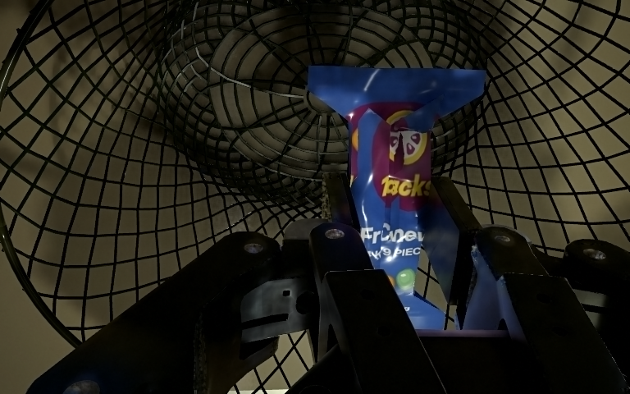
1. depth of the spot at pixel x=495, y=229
12.8 cm
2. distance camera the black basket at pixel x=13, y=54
13.4 cm
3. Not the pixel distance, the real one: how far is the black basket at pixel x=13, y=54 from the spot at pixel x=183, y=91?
11.5 cm
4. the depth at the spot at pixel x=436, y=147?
26.7 cm
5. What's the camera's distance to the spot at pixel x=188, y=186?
27.0 cm
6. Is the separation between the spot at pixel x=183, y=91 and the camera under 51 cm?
yep
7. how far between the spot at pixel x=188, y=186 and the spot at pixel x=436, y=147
12.5 cm
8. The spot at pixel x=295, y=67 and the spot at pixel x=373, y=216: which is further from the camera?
the spot at pixel x=295, y=67
